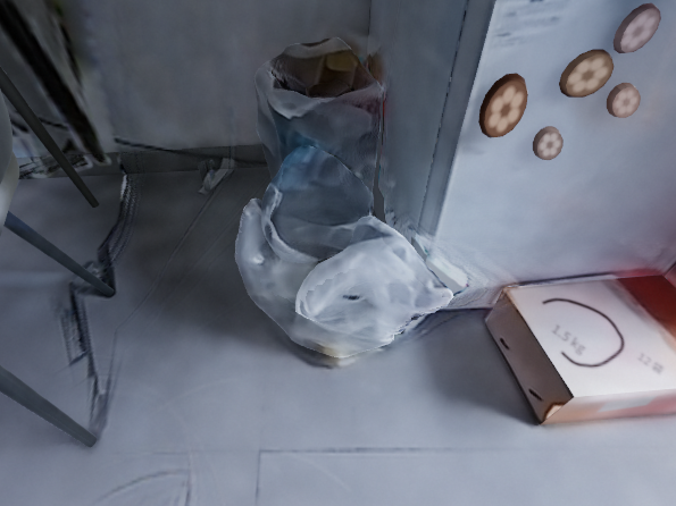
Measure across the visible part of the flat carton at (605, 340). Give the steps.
Actual span ≈ 21.7 cm
Endpoints: (600, 280), (612, 418)
Apparent span = √((612 − 600)² + (418 − 280)²) = 139 px
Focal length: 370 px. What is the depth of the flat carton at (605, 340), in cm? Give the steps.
Depth = focal length × actual span ÷ apparent span = 370 × 21.7 ÷ 139 = 57.8 cm
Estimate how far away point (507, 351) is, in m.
0.651
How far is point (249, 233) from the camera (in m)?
0.675
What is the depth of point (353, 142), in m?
0.691
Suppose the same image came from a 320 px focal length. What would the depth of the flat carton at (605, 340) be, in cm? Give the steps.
Depth = focal length × actual span ÷ apparent span = 320 × 21.7 ÷ 139 = 50.0 cm
